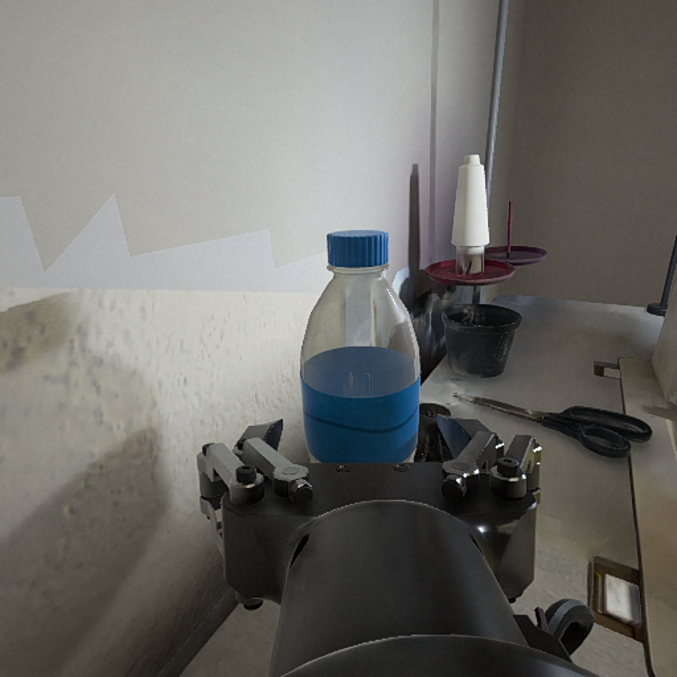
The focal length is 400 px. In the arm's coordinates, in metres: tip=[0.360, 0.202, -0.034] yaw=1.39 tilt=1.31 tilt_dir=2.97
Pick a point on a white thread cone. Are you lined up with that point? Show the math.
White thread cone: at (472, 183)
Where the gripper would land if lowered vertically: (359, 431)
Offset right in the picture ≈ 0.169 m
Offset up in the picture ≈ 0.370 m
Picture right, in the arm's axes = (cos(yaw), sin(yaw)) = (cos(1.39), sin(1.39)) = (0.180, 0.984)
Picture up, in the arm's axes = (-sin(yaw), cos(yaw)) = (-0.984, 0.180)
Move = offset right × picture right + offset up × picture up = 0.169 × (0.180, 0.984) + 0.370 × (-0.984, 0.180) = (-0.334, 0.233) m
Target = tip + move = (0.360, 0.202) + (-0.334, 0.233) = (0.026, 0.435) m
Distance to move = √((-0.334)² + 0.233²) = 0.407 m
Lined up (within 0.02 m)? 0.407 ≥ 0.02, so no
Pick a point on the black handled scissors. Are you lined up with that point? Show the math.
Black handled scissors: at (577, 431)
Where the gripper would land if lowered vertically: (359, 431)
Offset right in the picture ≈ 0.221 m
Offset up in the picture ≈ 0.138 m
Picture right, in the arm's axes = (cos(yaw), sin(yaw)) = (cos(1.39), sin(1.39)) = (0.180, 0.984)
Picture up, in the arm's axes = (-sin(yaw), cos(yaw)) = (-0.984, 0.180)
Move = offset right × picture right + offset up × picture up = 0.221 × (0.180, 0.984) + 0.138 × (-0.984, 0.180) = (-0.096, 0.242) m
Target = tip + move = (0.360, 0.202) + (-0.096, 0.242) = (0.264, 0.444) m
Distance to move = √((-0.096)² + 0.242²) = 0.260 m
Lined up (within 0.02 m)? 0.260 ≥ 0.02, so no
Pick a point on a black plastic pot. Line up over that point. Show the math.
Black plastic pot: at (476, 355)
Where the gripper would land if lowered vertically: (359, 431)
Offset right in the picture ≈ 0.164 m
Offset up in the picture ≈ 0.278 m
Picture right, in the arm's axes = (cos(yaw), sin(yaw)) = (cos(1.39), sin(1.39)) = (0.180, 0.984)
Picture up, in the arm's axes = (-sin(yaw), cos(yaw)) = (-0.984, 0.180)
Move = offset right × picture right + offset up × picture up = 0.164 × (0.180, 0.984) + 0.278 × (-0.984, 0.180) = (-0.244, 0.211) m
Target = tip + move = (0.360, 0.202) + (-0.244, 0.211) = (0.116, 0.413) m
Distance to move = √((-0.244)² + 0.211²) = 0.323 m
Lined up already (within 0.02 m)? 0.323 ≥ 0.02, so no
